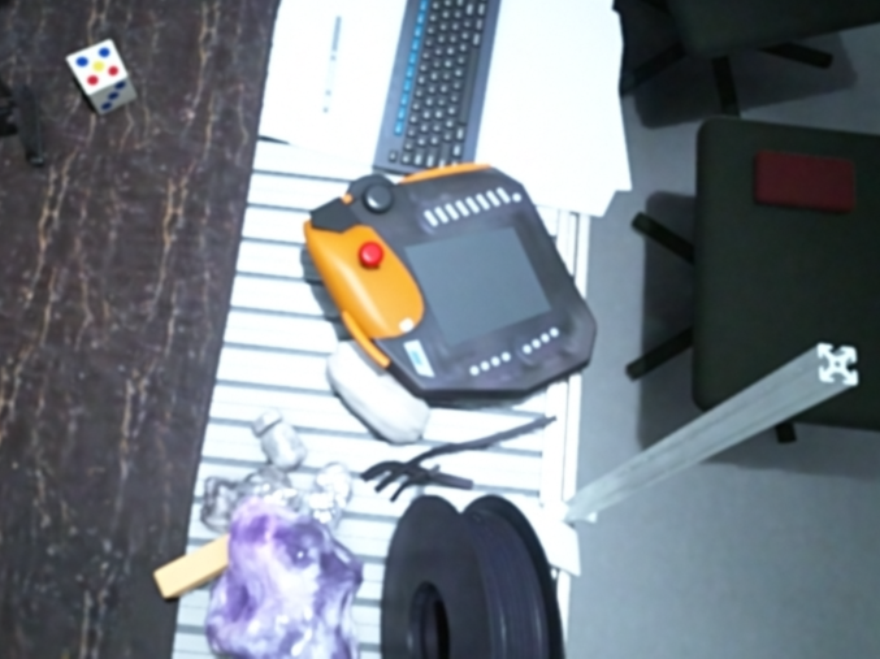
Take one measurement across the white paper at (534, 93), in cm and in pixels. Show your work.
True span ≈ 17.2 cm
Endpoints: (487, 86), (619, 107)
Span in the image = sqrt((619 - 487)^2 + (107 - 86)^2) = 134 px
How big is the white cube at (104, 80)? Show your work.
True span ≈ 7.6 cm
Endpoints: (88, 48), (117, 106)
Span in the image = sqrt((117 - 88)^2 + (106 - 48)^2) = 65 px
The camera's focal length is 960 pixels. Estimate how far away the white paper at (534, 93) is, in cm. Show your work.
Depth = focal length * true span / span in the image = 960 * 17.2 / 134 = 123.2 cm
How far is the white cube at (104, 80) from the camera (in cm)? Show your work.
Depth = focal length * true span / span in the image = 960 * 7.6 / 65 = 112.2 cm
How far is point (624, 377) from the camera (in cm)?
190.9
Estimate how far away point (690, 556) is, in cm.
181.2
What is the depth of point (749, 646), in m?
1.77
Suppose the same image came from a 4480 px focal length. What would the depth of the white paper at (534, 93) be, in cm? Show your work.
Depth = focal length * true span / span in the image = 4480 * 17.2 / 134 = 575.0 cm
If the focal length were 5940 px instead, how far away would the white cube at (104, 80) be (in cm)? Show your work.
Depth = focal length * true span / span in the image = 5940 * 7.6 / 65 = 694.5 cm
